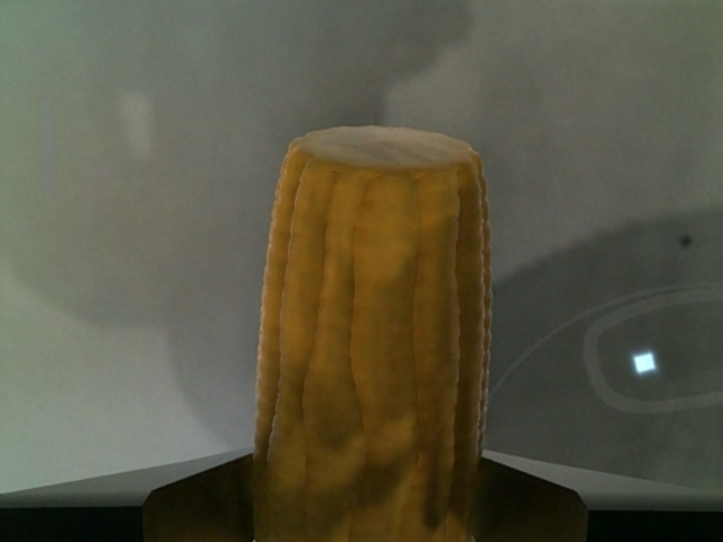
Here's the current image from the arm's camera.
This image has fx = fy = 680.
Depth to the yellow corn located at 362,225, please.
116 mm
Tell me the distance between the camera and pixel 415,50.
174 mm
From this vantage point, how far off is pixel 231,279?
204 mm
How far away does pixel 520,461 sit from the point where this was shot?
144 mm
How far does pixel 231,279 sit from the yellow corn located at 362,225?
96 mm
Pixel 351,40 — depth?
173 mm
